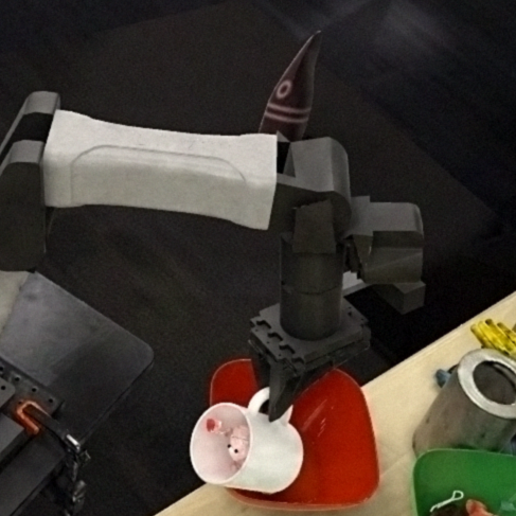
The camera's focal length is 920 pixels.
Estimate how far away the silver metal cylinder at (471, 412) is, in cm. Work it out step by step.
True size ≈ 10.1 cm
Endpoints: (439, 391), (510, 438)
Size in pixels = sqrt((510 - 439)^2 + (438 - 391)^2) = 85 px
Distance = focal length * true size / size in pixels = 920 * 10.1 / 85 = 109.3 cm
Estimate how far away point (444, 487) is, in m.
1.127
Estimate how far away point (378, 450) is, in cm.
118.2
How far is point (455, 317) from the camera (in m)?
2.665
